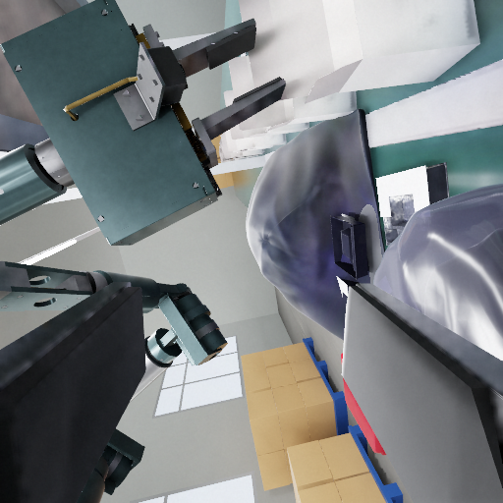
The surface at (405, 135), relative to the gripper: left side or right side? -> right
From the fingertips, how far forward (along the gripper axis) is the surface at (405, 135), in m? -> 0.257
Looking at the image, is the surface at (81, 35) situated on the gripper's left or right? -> left
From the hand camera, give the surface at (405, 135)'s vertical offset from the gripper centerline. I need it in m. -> up: 0.096
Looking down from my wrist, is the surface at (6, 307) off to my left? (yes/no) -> yes
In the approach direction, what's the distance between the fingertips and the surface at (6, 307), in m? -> 0.182
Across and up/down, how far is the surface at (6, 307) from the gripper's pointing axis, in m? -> left: 0.208, then down: 0.065
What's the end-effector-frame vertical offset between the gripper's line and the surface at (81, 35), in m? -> up: 0.138
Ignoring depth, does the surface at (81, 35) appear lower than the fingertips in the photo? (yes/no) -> no
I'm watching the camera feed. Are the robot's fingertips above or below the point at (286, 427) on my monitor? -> above
